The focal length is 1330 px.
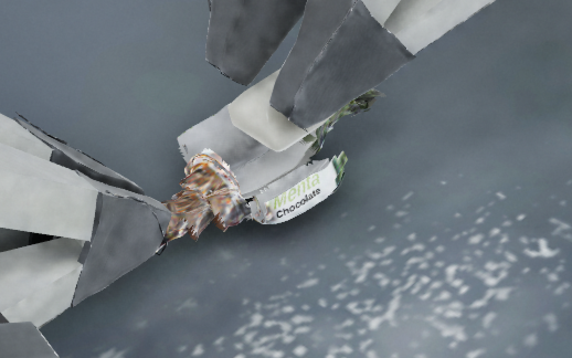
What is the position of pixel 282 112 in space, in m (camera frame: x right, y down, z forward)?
(-0.001, -0.013, 0.262)

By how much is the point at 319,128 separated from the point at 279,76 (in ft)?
0.11

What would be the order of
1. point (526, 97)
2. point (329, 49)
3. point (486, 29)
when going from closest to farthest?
1. point (329, 49)
2. point (526, 97)
3. point (486, 29)

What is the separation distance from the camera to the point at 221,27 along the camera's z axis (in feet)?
0.90

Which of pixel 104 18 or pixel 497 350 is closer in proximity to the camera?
pixel 497 350

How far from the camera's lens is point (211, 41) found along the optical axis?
27.7cm

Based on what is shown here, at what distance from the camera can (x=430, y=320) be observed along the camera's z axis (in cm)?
26.9

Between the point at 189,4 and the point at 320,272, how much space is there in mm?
115

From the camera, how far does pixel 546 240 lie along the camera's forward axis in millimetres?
282

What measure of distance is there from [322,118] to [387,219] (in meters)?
0.04

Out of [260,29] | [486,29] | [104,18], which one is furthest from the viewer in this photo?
[104,18]

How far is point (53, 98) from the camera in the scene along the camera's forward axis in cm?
34.4

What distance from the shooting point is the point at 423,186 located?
11.81 inches

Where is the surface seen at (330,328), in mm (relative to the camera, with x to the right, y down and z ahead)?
(9, 30, 270)

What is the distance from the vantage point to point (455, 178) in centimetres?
30.1

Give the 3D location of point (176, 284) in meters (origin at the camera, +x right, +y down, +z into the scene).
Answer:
(-0.024, 0.023, 0.286)

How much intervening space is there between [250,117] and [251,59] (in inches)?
0.52

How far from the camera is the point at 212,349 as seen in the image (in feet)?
0.89

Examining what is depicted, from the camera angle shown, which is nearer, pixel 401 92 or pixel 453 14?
pixel 453 14

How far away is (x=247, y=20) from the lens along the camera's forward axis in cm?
27.5

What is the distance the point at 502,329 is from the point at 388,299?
0.081 ft

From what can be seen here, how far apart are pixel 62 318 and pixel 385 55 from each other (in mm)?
89

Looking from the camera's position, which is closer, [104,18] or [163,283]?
[163,283]
